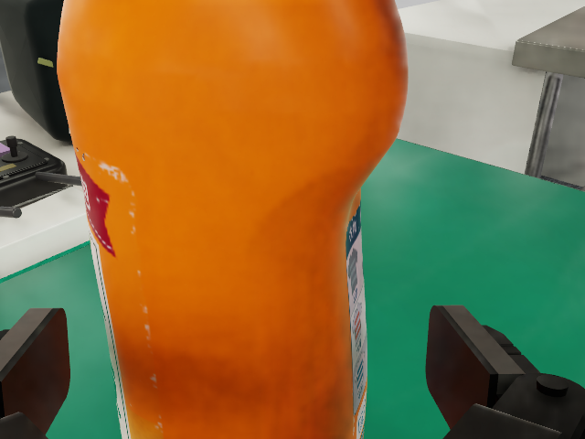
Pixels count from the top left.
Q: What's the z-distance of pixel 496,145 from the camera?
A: about 1.632 meters
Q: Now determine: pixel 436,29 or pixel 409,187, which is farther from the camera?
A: pixel 436,29
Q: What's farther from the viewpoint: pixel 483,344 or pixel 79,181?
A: pixel 79,181
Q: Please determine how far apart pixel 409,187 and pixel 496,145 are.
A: about 0.956 meters
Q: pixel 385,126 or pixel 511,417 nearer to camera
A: pixel 511,417
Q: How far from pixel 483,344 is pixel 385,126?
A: about 0.048 meters
